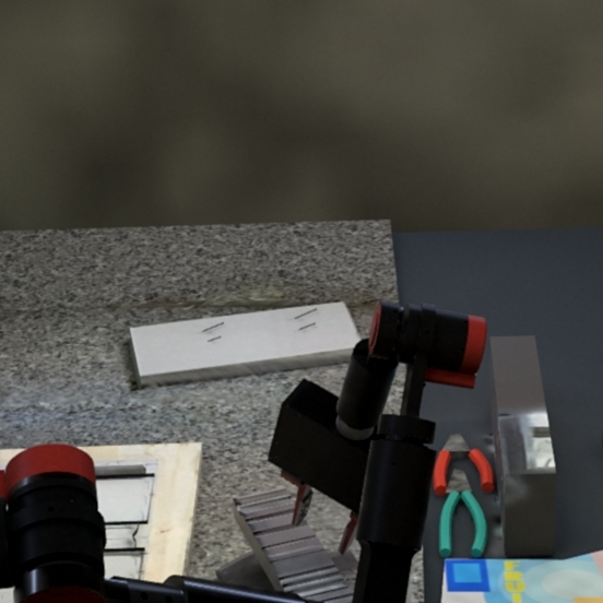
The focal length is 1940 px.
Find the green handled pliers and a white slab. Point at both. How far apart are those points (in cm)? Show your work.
Green handled pliers: pixel (459, 485), depth ≈ 228.3 cm
White slab: pixel (315, 344), depth ≈ 255.1 cm
Gap in the image plane ≈ 22.8 cm
Depth gap = 255.1 - 228.3 = 26.8 cm
Distance = √(gap in the image plane² + depth gap²) = √(22.8² + 26.8²) = 35.2 cm
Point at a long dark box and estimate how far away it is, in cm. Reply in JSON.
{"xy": [524, 429], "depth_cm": 219.9}
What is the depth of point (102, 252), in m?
2.879
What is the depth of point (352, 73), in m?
3.501
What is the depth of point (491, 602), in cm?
209.4
